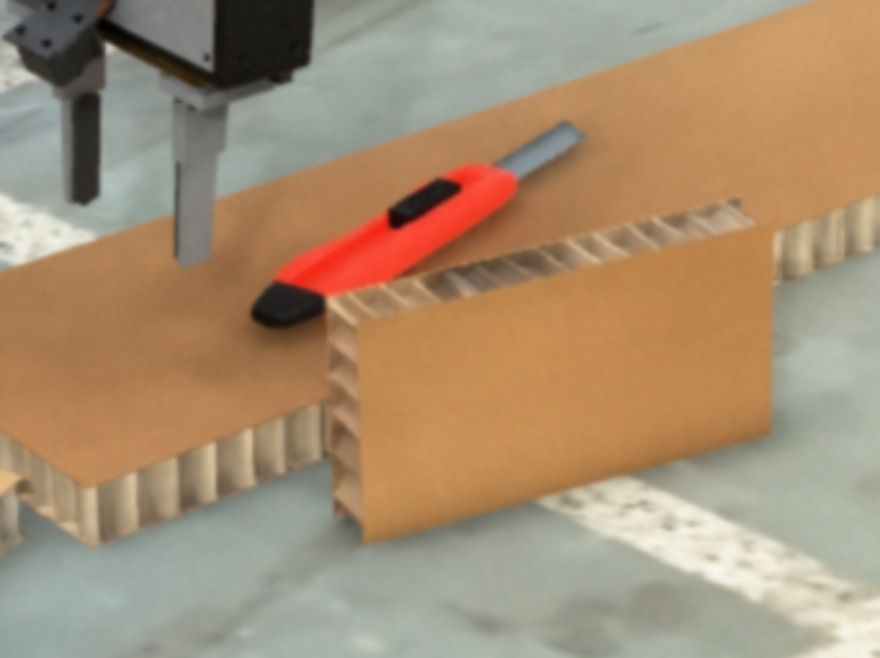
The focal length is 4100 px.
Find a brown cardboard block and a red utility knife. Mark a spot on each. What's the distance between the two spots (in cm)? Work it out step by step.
Brown cardboard block: pixel (423, 363), depth ≈ 152.8 cm
Red utility knife: pixel (477, 196), depth ≈ 172.9 cm
Offset in the image plane ≈ 7.3 cm
Depth offset = 172.9 − 152.8 = 20.1 cm
Total distance = √(offset in the image plane² + depth offset²) = √(7.3² + 20.1²) = 21.4 cm
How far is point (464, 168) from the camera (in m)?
1.755
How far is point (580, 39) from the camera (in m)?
1.988
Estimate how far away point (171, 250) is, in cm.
172.0
